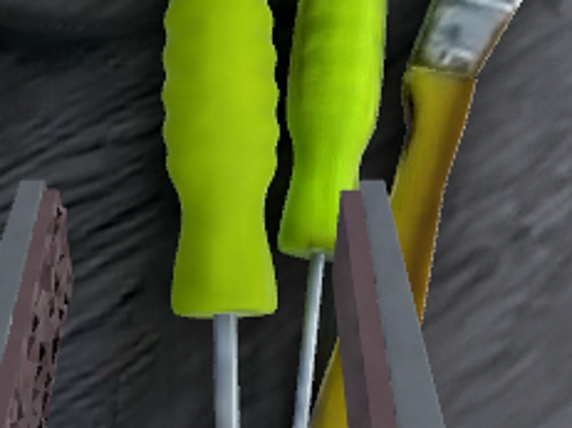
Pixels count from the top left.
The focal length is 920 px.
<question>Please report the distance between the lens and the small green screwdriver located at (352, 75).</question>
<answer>199 millimetres.</answer>
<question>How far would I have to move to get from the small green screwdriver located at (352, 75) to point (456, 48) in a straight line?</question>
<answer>33 millimetres.</answer>
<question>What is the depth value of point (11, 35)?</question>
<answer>207 millimetres.</answer>
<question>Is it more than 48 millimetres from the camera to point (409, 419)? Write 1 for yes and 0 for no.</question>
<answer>1</answer>
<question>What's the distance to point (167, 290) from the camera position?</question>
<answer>202 millimetres.</answer>
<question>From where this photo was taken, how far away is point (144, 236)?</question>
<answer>203 millimetres.</answer>
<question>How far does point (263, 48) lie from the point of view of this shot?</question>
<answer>194 millimetres.</answer>
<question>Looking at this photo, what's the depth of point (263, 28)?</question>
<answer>197 millimetres.</answer>
